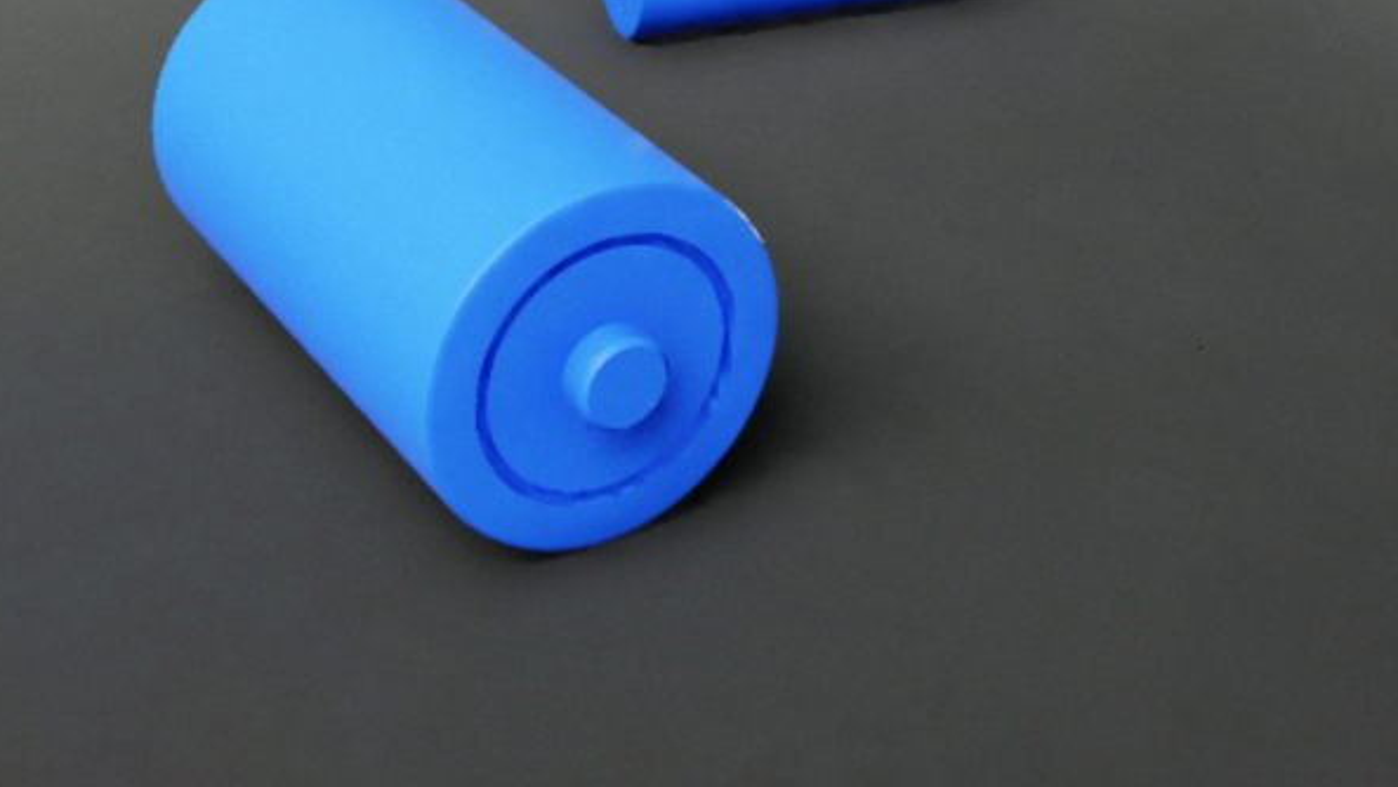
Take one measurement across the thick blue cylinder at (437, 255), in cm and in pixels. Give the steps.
Actual span ≈ 3.2 cm
Edge pixels: (324, 369), (593, 100)
Span in the image = sqrt((593 - 324)^2 + (369 - 100)^2) = 380 px
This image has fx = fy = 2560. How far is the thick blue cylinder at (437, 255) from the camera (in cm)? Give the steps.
Depth = focal length * actual span / span in the image = 2560 * 3.2 / 380 = 21.6 cm
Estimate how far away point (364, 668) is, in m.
0.197
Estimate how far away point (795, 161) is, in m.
0.273
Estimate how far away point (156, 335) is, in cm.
24.2
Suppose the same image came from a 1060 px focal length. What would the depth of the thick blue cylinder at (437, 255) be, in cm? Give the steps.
Depth = focal length * actual span / span in the image = 1060 * 3.2 / 380 = 8.9 cm
